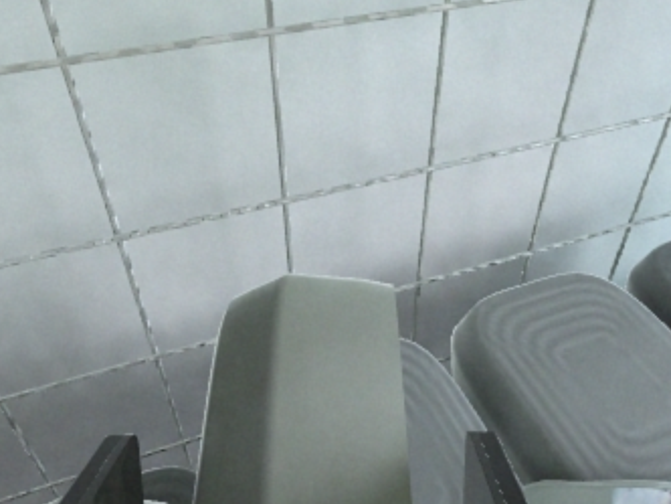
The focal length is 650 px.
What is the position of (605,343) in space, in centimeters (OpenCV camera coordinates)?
(10.8, 3.7, 25.6)

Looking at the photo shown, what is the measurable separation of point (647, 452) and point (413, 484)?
0.270 feet

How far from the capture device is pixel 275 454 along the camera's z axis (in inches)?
5.11

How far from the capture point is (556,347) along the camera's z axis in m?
0.254

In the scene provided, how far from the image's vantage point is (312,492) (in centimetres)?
12.5

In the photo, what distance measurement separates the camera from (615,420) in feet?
0.750

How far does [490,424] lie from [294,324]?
0.430ft

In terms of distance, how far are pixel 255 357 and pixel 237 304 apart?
0.021m

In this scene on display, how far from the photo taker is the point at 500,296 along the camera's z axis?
10.90 inches

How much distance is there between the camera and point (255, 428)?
13.5cm

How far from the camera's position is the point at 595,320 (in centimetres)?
26.5

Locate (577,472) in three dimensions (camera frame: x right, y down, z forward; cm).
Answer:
(8.1, 7.4, 21.4)

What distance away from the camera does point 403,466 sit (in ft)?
0.427

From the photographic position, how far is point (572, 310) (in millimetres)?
269

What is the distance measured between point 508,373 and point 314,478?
0.138m

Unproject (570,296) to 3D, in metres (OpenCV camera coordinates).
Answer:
(0.101, 0.020, 0.275)
